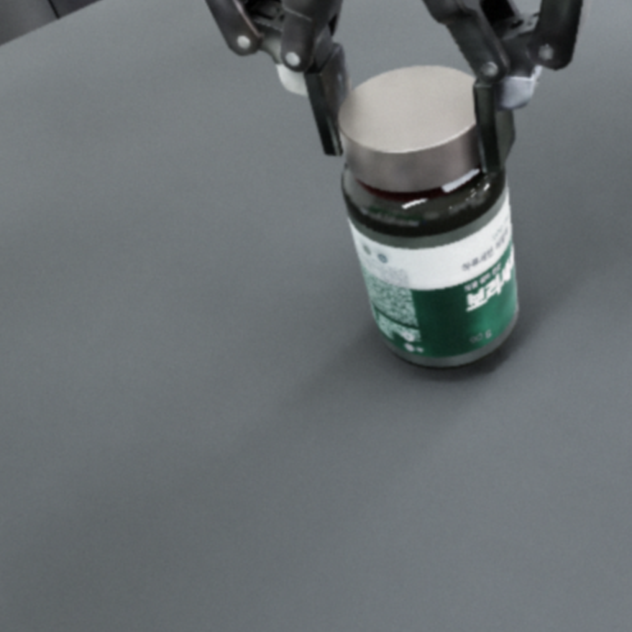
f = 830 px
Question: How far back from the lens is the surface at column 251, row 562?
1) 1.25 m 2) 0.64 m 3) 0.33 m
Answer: 3)

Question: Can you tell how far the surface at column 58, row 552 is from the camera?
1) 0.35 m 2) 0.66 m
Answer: 1)

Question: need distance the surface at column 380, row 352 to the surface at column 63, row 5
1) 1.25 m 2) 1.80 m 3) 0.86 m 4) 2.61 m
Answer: 1)

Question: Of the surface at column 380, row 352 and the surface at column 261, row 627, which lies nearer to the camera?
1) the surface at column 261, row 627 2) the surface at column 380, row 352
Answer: 1)

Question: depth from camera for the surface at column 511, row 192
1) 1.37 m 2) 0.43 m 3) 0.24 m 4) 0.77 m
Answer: 2)

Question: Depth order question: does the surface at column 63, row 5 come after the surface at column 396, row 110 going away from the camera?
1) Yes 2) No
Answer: 1)

